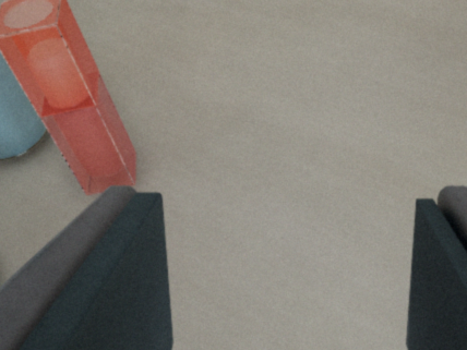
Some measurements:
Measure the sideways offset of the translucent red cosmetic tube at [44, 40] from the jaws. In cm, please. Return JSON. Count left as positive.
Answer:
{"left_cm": 7.6}
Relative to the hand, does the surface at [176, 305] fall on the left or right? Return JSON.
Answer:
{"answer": "left"}
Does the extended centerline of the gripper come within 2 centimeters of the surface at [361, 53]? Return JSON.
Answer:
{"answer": false}
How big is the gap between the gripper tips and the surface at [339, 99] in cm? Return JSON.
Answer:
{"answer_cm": 18.9}
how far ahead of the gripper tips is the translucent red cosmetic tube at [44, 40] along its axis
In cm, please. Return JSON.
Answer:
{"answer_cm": 12.2}
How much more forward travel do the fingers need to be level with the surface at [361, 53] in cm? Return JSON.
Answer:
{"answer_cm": 21.3}
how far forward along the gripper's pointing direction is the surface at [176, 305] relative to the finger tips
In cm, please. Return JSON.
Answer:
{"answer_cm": 11.0}
